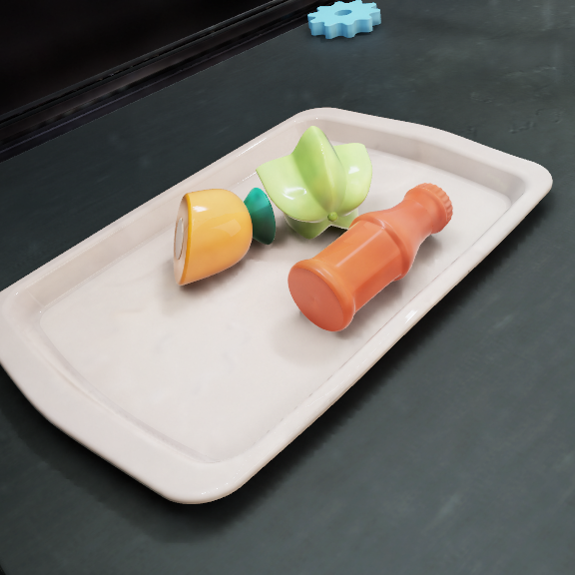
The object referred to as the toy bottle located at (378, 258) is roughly 3 inches long.
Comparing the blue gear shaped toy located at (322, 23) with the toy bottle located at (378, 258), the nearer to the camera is the toy bottle.
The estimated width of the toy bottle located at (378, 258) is 1 inch.
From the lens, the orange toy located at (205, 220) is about 10 inches away.
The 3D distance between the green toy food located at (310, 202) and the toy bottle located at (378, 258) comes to 2 inches.
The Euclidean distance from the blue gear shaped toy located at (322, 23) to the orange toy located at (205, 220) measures 11 inches.
